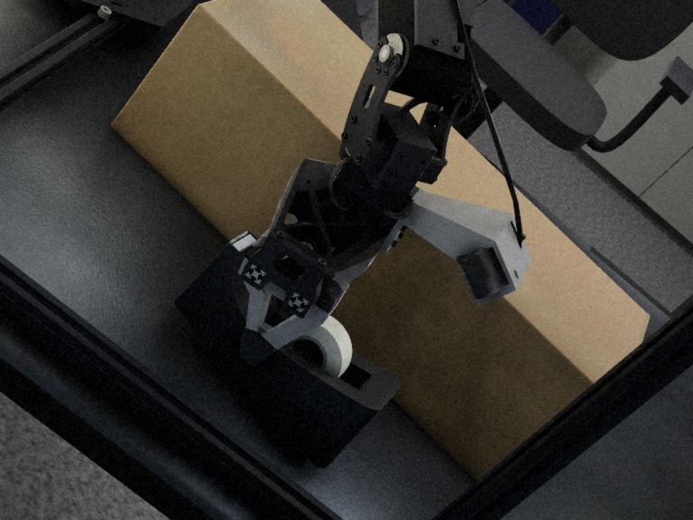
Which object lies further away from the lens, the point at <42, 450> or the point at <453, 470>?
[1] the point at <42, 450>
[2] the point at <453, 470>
[1] the point at <42, 450>

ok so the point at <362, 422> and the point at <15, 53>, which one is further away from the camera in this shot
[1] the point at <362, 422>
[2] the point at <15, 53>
[2] the point at <15, 53>

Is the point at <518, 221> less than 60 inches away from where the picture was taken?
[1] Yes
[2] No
[1] Yes

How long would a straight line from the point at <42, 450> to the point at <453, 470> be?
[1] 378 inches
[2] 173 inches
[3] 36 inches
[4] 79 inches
[3] 36 inches

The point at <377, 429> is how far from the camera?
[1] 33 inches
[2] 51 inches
[1] 33 inches

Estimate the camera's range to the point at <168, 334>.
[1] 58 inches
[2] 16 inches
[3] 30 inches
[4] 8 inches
[3] 30 inches

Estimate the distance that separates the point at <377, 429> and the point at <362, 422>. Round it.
5 inches.

